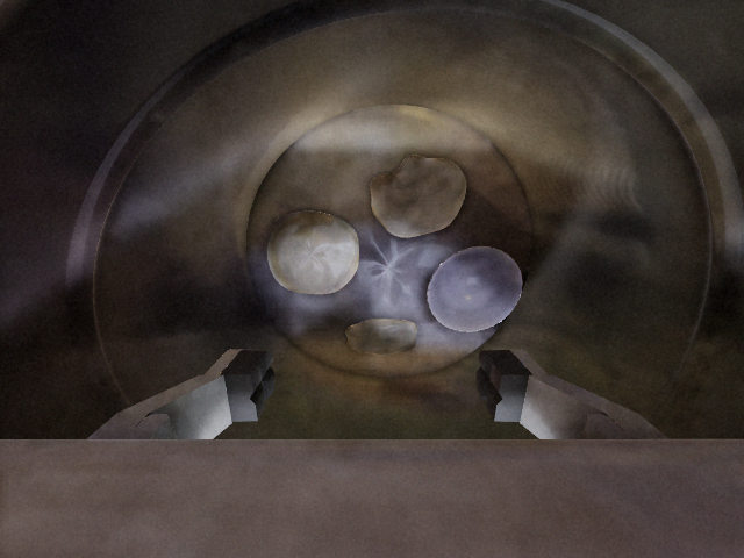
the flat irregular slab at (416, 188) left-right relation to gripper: right
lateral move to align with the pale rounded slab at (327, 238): left: 7.0 centimetres
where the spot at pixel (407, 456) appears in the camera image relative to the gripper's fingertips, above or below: below
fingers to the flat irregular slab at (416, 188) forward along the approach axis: 32.2 centimetres
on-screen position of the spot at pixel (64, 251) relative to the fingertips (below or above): above
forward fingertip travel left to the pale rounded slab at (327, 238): 33.1 centimetres
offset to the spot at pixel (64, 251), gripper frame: left: 17.9 centimetres, then up: 3.0 centimetres, then forward: 6.6 centimetres
